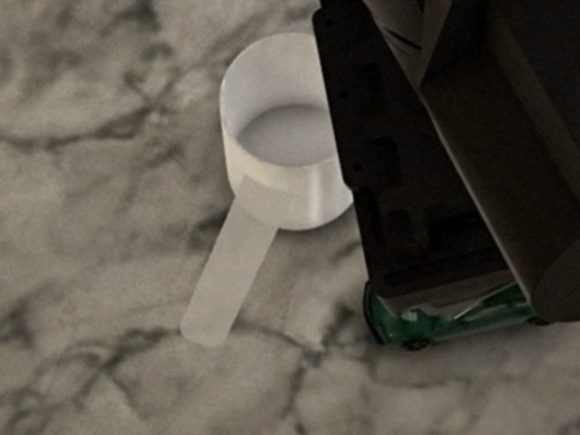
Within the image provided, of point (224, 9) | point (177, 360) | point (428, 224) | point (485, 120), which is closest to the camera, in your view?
point (485, 120)

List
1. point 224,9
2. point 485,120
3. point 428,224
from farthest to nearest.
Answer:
point 224,9, point 428,224, point 485,120

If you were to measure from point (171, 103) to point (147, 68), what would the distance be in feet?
0.05

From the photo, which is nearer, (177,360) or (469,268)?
(469,268)

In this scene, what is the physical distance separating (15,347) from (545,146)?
33.4 cm

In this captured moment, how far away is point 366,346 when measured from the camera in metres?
0.74

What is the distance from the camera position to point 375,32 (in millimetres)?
585

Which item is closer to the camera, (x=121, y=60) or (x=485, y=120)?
(x=485, y=120)

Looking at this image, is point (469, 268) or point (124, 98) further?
point (124, 98)

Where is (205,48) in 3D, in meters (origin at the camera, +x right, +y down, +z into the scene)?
(-0.028, -0.056, 0.788)

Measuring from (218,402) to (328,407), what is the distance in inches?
1.36

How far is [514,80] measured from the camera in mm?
449

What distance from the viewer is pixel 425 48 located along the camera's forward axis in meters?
0.47

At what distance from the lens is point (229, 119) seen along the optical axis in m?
0.75

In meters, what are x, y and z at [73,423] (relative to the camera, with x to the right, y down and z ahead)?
(-0.067, 0.064, 0.737)

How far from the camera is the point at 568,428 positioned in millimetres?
733

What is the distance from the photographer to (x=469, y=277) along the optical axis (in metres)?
0.58

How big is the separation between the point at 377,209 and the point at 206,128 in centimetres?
19.4

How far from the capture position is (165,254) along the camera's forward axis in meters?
0.76

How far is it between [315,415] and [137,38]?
145 millimetres

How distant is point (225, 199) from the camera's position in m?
0.77

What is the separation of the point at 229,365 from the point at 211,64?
10.6 cm

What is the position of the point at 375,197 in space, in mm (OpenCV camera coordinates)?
(21, -5, 577)
